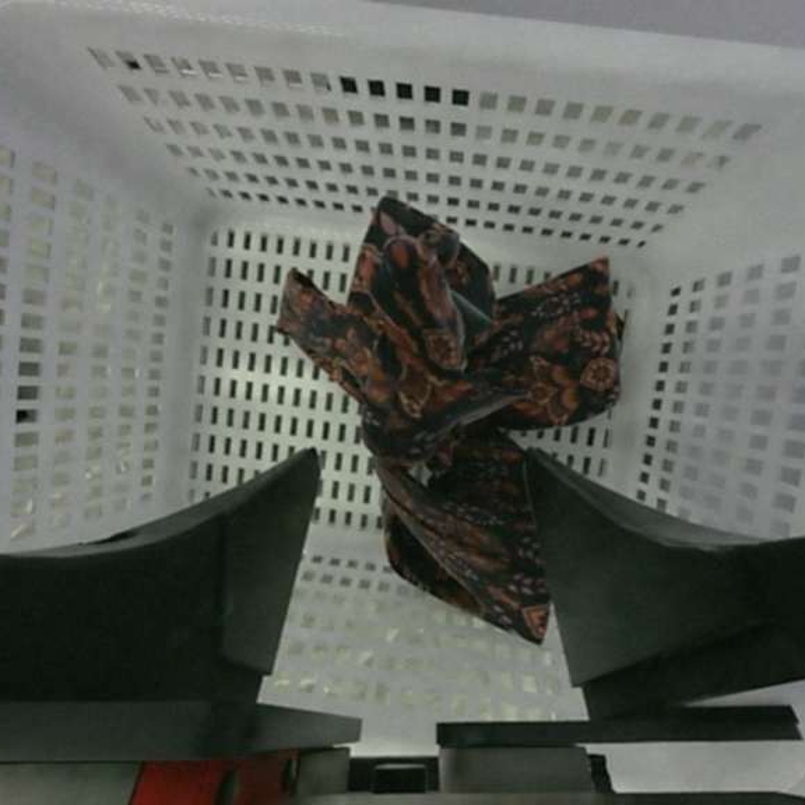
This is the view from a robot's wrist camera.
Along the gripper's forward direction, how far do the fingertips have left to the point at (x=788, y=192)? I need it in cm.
8.0 cm or so.
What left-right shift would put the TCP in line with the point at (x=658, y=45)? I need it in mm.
79 mm right, more or less.
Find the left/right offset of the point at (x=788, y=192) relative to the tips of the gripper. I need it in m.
Maybe 0.146 m right.
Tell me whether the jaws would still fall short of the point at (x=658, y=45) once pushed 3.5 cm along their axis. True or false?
true
